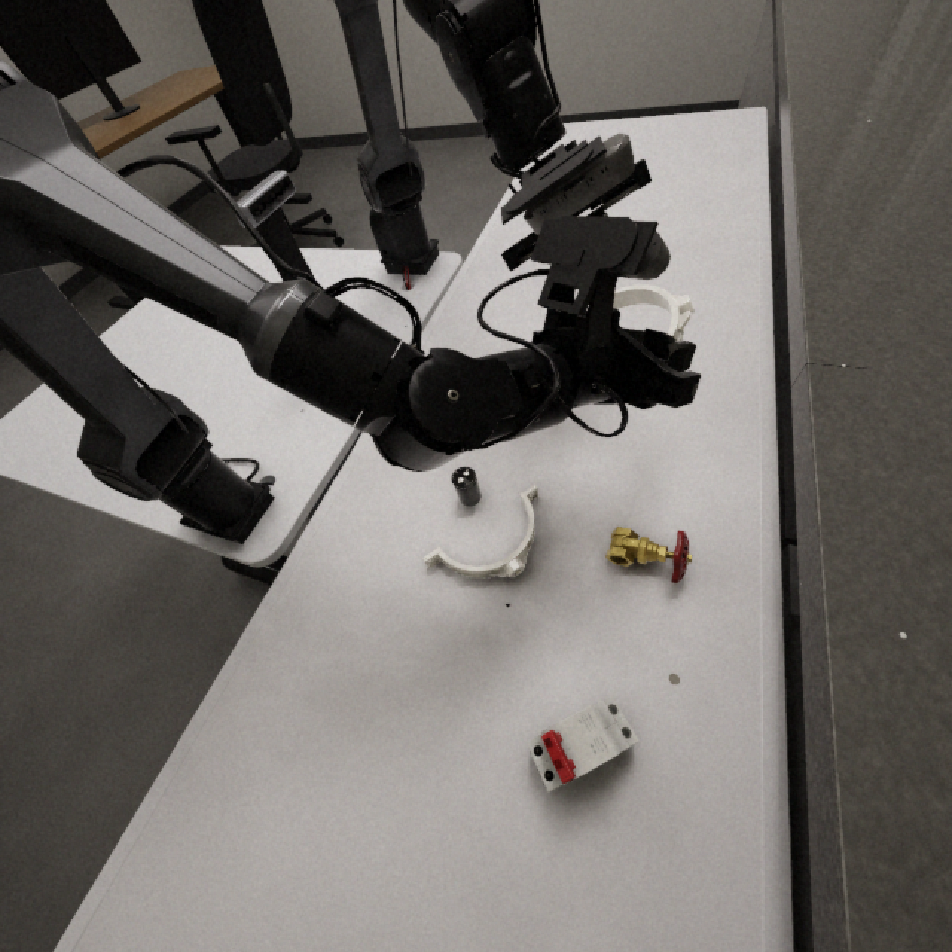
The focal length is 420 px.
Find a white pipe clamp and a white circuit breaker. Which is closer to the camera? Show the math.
White pipe clamp: pixel (679, 311), depth ≈ 35.9 cm
White circuit breaker: pixel (589, 747), depth ≈ 28.9 cm
Depths: 28.9 < 35.9
Answer: white circuit breaker
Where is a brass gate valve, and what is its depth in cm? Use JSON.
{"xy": [647, 551], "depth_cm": 39.6}
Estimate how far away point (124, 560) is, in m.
1.48
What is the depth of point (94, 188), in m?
0.18
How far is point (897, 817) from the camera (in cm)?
22.4
